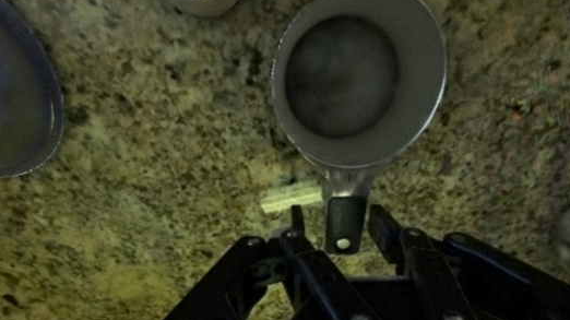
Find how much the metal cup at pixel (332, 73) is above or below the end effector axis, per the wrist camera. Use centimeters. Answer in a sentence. I'd say 9.3 cm up.
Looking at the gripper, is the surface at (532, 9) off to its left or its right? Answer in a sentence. That's right.
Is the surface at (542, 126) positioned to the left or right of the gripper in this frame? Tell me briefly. Right for the surface at (542, 126).
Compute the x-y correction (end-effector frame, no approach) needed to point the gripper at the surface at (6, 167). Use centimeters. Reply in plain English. 23.8 cm to the left and 3.0 cm up to line up with the surface at (6, 167).
